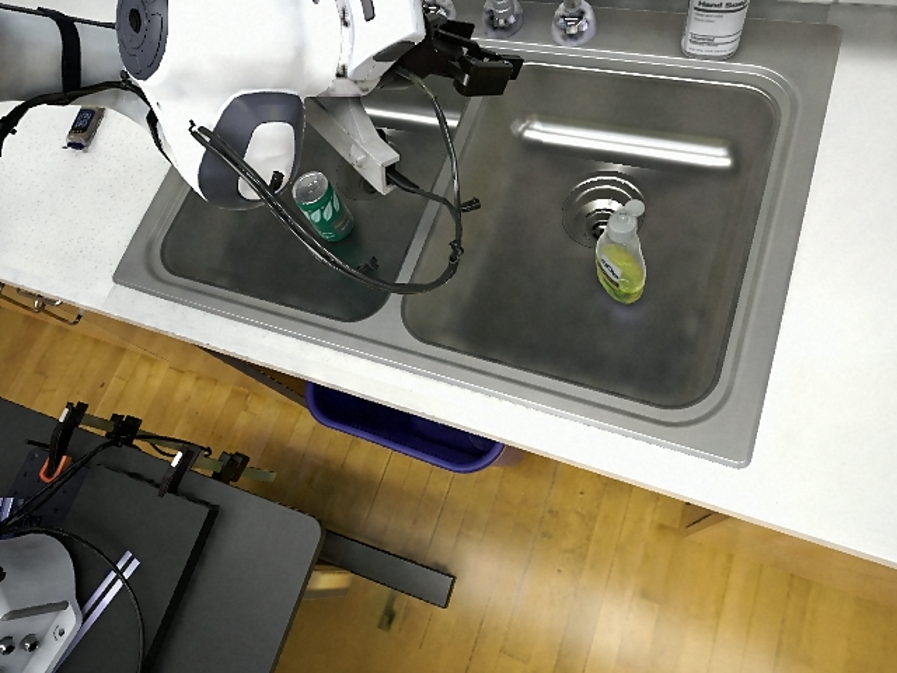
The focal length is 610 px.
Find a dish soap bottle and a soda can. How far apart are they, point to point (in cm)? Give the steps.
Dish soap bottle: pixel (618, 264), depth ~ 73.0 cm
Soda can: pixel (320, 199), depth ~ 86.0 cm
Gap in the image plane ~ 39.6 cm
Depth gap = 86.0 - 73.0 = 13.0 cm
Total distance = sqrt(gap in the image plane**2 + depth gap**2) = sqrt(39.6**2 + 13.0**2) = 41.7 cm
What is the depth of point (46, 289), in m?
0.878
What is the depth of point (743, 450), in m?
0.592
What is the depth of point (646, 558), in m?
1.357
